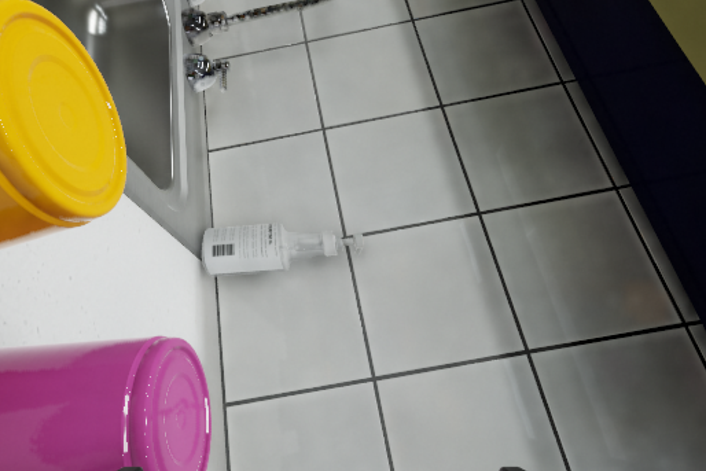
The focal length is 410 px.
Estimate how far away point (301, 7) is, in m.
0.69
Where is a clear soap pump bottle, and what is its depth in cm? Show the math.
Location: (269, 238)
Endpoints: (202, 253), (363, 240)
Apparent span = sqrt((363 - 202)**2 + (253 - 240)**2) = 162 px
Real span ~ 21.8 cm
Distance from the camera = focal length * real span / apparent span = 410 * 21.8 / 162 = 55.2 cm
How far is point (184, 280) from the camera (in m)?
0.49
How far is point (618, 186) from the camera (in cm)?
60.3
